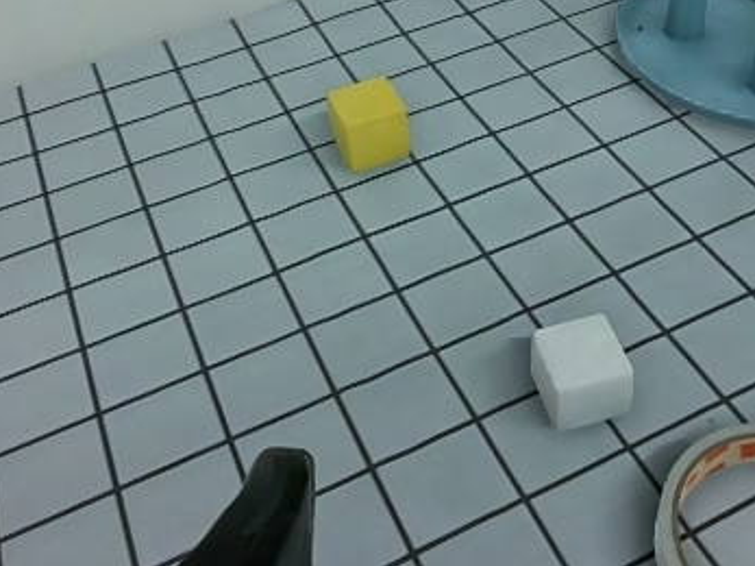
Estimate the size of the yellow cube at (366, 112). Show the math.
Physical size ~ 4.6 cm
Opposite edges: (356, 82), (383, 162)
Size in pixels = sqrt((383 - 356)**2 + (162 - 82)**2) = 84 px
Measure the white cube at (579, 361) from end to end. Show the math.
Physical size ~ 4.1 cm
Opposite edges: (568, 322), (596, 421)
Size in pixels = sqrt((596 - 568)**2 + (421 - 322)**2) = 103 px
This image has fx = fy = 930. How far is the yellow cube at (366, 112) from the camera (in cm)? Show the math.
Depth = focal length * physical size / size in pixels = 930 * 4.6 / 84 = 50.9 cm
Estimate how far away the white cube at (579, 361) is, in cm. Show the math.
Depth = focal length * physical size / size in pixels = 930 * 4.1 / 103 = 37.0 cm
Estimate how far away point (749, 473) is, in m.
0.358
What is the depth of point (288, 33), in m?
0.614
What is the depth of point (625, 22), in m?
0.587
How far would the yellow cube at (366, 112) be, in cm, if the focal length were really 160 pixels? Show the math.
Depth = focal length * physical size / size in pixels = 160 * 4.6 / 84 = 8.8 cm
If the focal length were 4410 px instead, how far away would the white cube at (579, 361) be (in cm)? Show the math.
Depth = focal length * physical size / size in pixels = 4410 * 4.1 / 103 = 175.5 cm
